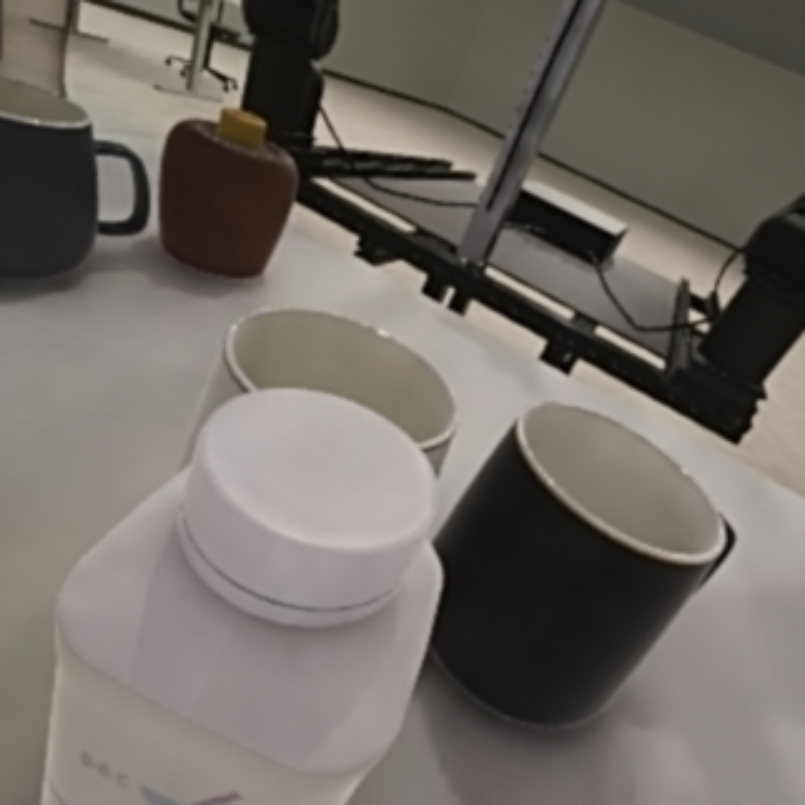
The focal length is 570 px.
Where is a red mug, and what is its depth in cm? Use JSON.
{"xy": [214, 211], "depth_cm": 38.1}
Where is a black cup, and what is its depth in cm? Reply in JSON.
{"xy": [573, 495], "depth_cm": 26.1}
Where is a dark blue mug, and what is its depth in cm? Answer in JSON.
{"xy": [16, 151], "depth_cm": 27.6}
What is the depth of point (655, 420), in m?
0.517
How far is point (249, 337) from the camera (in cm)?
20.1
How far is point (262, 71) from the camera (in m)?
0.656
